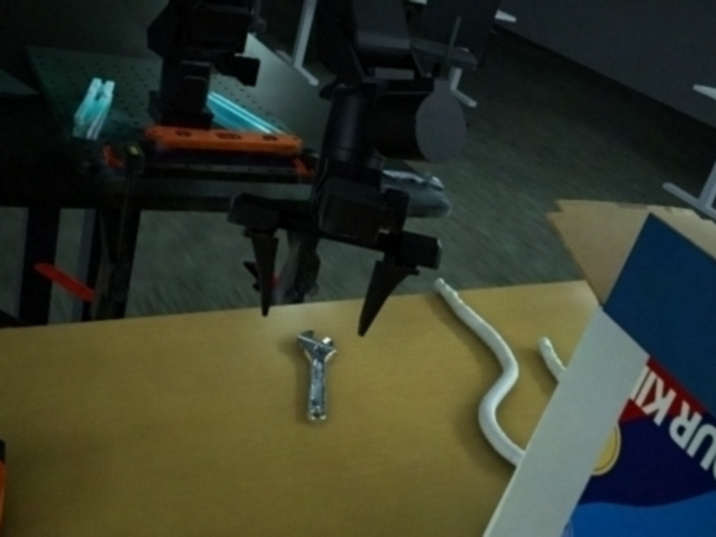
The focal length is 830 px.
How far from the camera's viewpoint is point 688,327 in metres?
0.497

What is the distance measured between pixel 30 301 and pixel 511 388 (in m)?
1.481

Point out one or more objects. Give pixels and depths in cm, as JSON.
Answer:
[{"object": "silver spanner", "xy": [316, 353], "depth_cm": 83.7}, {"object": "orange spirit level", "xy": [266, 153], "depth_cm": 99.6}, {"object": "white rope", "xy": [502, 384], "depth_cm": 86.4}]

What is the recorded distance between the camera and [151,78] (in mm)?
1202

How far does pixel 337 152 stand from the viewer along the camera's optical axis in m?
0.712

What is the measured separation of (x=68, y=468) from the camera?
24.65 inches

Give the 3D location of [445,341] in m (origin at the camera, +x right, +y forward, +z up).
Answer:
(0.100, 0.948, -0.083)

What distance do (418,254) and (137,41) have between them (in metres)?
0.883

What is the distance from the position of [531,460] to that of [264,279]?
269 millimetres

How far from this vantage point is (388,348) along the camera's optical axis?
90.1 cm

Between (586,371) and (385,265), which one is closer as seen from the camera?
(586,371)

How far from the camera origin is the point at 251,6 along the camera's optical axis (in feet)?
4.241

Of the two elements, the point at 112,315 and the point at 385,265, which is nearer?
the point at 385,265

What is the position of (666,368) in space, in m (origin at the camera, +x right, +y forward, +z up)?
(0.190, 0.511, -0.062)

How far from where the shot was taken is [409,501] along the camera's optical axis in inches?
27.19

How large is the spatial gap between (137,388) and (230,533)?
18.1 cm

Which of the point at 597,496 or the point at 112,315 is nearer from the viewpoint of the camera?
the point at 597,496

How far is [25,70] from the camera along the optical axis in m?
1.136
